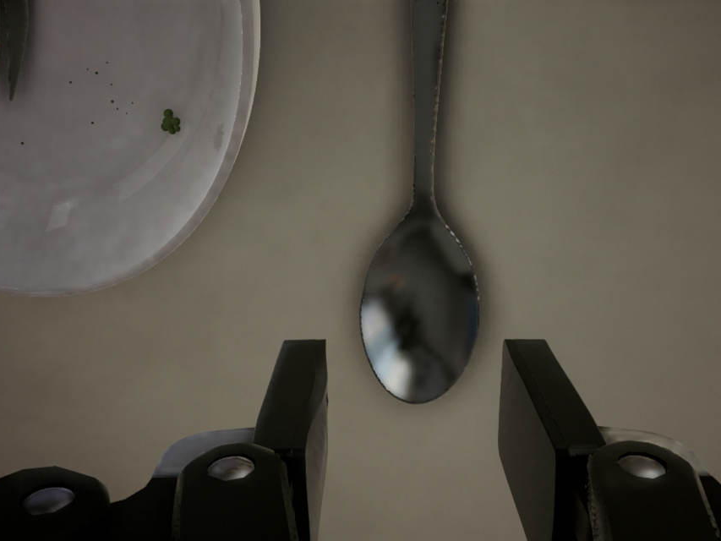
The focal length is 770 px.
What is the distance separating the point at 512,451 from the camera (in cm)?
12.0

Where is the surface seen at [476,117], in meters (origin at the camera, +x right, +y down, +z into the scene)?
(0.035, -0.046, 0.233)

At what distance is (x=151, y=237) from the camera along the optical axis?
234mm

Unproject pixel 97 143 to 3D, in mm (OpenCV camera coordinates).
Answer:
(-88, -43, 259)

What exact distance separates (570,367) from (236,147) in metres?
0.140

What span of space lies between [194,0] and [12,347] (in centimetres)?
18.5

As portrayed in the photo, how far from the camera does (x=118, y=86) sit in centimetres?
25.1

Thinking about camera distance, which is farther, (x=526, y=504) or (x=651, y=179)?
(x=651, y=179)

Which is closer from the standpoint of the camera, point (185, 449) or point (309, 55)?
point (185, 449)

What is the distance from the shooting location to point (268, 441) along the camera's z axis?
0.096m

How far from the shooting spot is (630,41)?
21.2 centimetres

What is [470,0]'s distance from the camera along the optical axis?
218 millimetres

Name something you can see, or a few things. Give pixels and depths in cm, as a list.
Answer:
- silver fork [20,16]: 24.6 cm
- silver spoon [440,283]: 26.0 cm

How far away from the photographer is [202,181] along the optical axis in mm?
224

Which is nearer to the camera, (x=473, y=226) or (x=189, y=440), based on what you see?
(x=189, y=440)

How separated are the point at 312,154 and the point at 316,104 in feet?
0.056

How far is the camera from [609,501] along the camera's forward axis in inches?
3.09

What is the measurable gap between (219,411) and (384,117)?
0.147m
